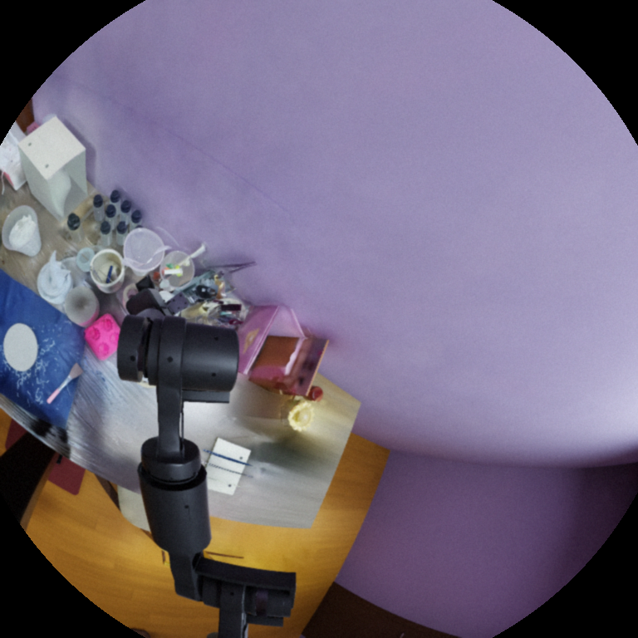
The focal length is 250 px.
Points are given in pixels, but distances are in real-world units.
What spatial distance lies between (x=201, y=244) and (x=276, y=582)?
55.5 cm

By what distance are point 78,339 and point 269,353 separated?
495 millimetres

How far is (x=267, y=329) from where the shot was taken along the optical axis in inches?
18.92

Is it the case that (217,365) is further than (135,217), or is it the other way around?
(135,217)

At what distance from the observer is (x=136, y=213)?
40.2cm

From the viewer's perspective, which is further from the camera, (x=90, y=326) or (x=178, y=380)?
(x=90, y=326)

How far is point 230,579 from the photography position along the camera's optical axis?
0.530 ft

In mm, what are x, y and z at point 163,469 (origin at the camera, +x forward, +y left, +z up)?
(155, 131, -127)

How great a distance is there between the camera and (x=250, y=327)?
502 millimetres

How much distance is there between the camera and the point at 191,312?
472 mm

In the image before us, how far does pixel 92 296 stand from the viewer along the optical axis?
362mm

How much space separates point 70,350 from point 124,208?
33.1 cm

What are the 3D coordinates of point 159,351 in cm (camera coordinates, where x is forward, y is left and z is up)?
(16.0, 12.0, -2.5)

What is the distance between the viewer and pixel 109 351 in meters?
0.41

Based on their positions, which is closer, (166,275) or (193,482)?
(193,482)

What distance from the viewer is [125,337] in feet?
0.49

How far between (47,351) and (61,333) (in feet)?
0.18
